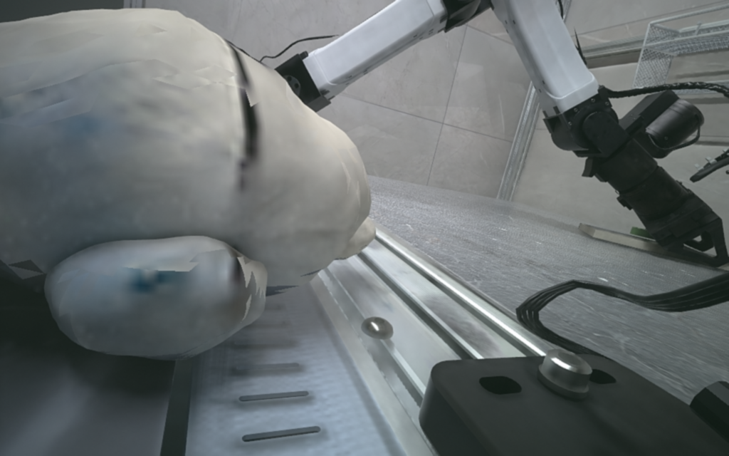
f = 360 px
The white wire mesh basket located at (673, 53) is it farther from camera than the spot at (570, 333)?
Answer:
Yes.
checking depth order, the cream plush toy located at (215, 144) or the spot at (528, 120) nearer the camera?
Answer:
The cream plush toy located at (215, 144).
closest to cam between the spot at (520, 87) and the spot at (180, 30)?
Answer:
The spot at (180, 30).
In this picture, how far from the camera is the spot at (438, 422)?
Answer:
Roughly 7.5 cm.
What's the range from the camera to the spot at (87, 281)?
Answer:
Roughly 6.2 cm.
